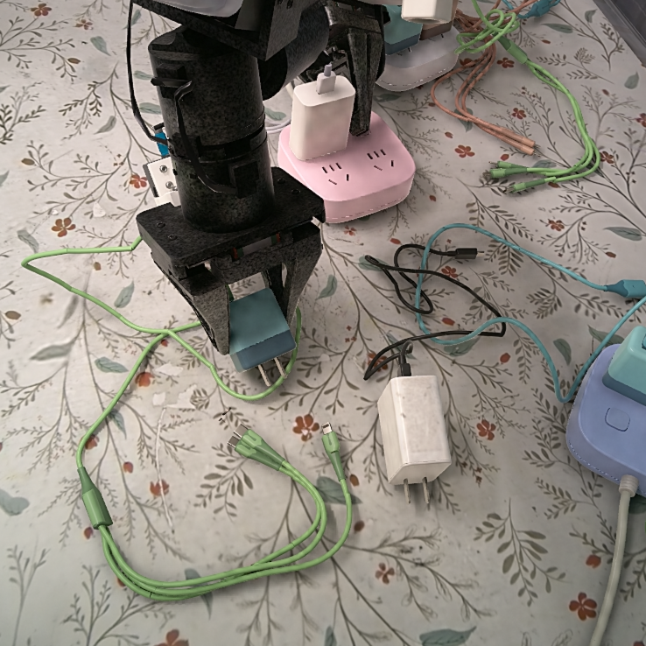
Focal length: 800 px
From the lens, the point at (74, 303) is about 58.5 cm away.
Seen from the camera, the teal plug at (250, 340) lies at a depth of 53.0 cm.
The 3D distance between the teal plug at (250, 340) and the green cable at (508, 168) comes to 31.1 cm.
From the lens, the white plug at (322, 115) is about 61.3 cm away.
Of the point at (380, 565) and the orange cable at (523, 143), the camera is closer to the point at (380, 565).
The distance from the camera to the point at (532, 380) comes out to 58.8 cm.
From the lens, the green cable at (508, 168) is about 70.5 cm away.
